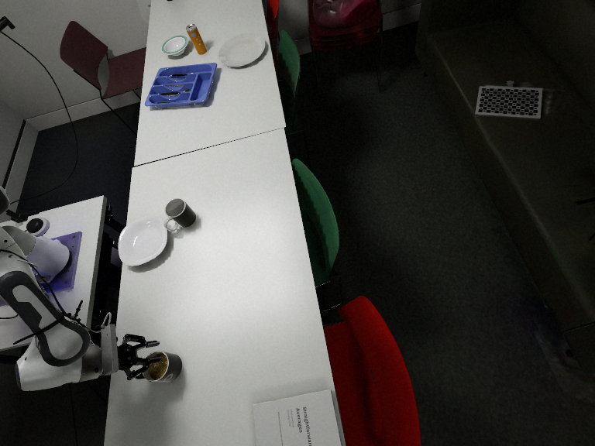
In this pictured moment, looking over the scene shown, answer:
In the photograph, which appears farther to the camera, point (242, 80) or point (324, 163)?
point (324, 163)

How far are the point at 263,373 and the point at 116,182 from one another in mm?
2159

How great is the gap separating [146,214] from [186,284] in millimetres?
403

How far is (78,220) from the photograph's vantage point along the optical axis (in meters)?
1.45

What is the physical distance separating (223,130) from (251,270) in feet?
2.40

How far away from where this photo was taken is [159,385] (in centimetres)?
108.0

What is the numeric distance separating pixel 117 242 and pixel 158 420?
5.200 feet

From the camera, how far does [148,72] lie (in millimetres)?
1883

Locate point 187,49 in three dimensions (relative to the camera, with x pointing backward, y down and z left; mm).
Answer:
(-1913, -1009, 643)

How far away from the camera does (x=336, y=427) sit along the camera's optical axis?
904mm

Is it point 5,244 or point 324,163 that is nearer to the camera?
point 5,244

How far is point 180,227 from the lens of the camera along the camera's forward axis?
1.35m

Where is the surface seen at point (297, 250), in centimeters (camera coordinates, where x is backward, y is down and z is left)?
(-120.6, 10.1, -0.1)

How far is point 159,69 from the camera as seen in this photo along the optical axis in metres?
1.80

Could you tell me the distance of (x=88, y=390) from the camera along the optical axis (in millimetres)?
1864

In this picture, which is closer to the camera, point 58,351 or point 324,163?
point 58,351

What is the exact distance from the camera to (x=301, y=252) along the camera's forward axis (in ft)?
3.93
